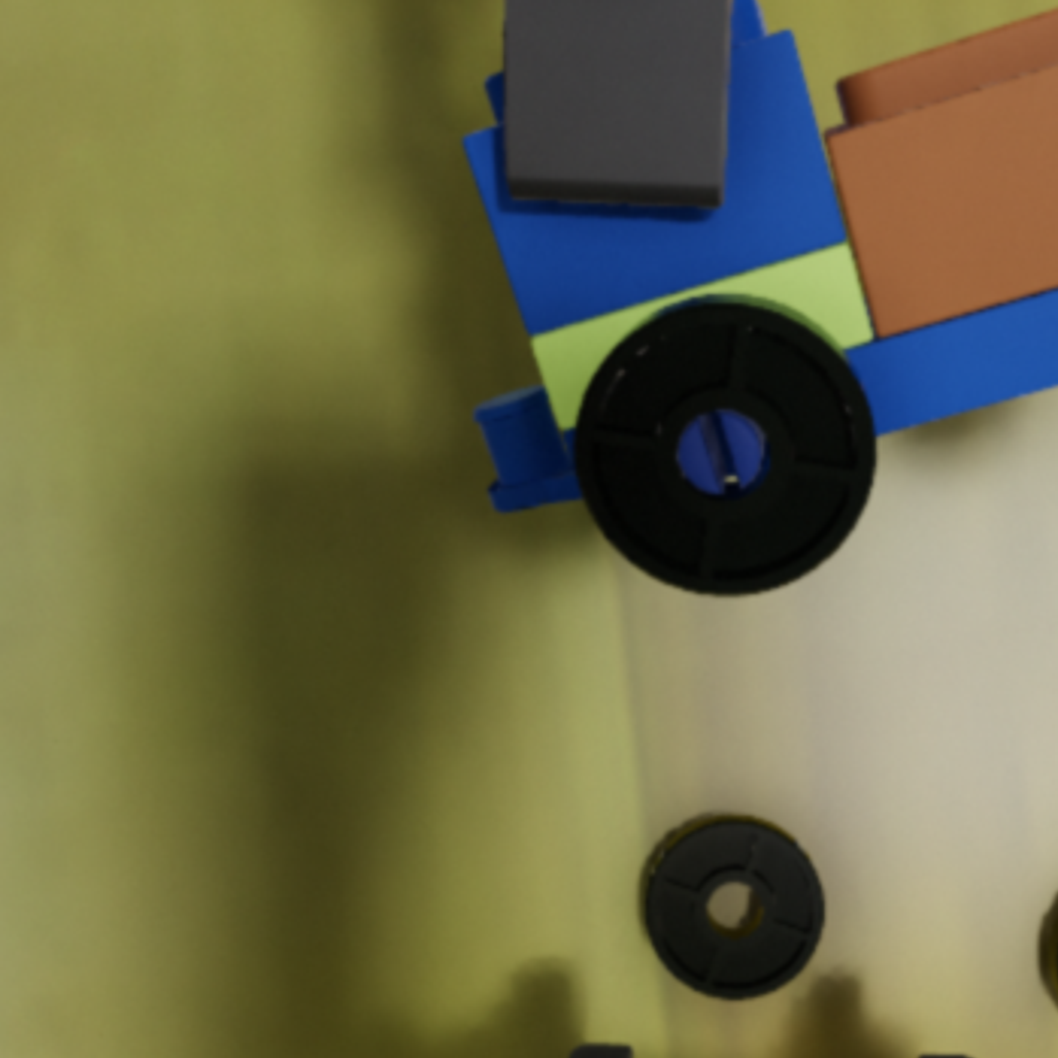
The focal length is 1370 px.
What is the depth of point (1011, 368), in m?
0.123
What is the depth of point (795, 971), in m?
0.204
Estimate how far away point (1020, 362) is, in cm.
12.3
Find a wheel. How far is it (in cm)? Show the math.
Pixel: (707, 941)
Endpoints: (735, 816), (735, 999)
Size in the image = 999 - 816 = 183 px
Real size ≈ 2.7 cm
Distance from the camera = focal length * real size / size in the image = 1370 * 2.7 / 183 = 20.2 cm
